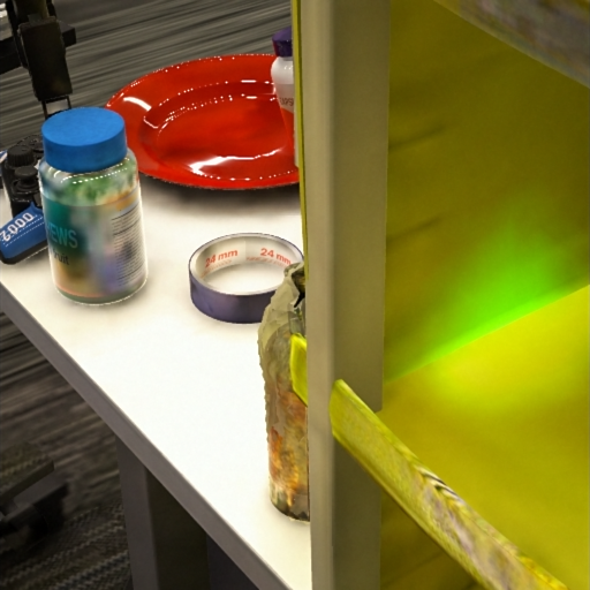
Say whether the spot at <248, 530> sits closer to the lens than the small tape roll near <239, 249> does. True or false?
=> True
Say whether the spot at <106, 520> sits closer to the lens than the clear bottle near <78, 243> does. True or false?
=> False
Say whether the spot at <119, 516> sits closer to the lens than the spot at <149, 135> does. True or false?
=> False
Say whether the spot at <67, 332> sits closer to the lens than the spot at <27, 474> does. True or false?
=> True
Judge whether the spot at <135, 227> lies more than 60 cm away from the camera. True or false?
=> True
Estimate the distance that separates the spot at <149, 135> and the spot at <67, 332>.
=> 29.5 cm
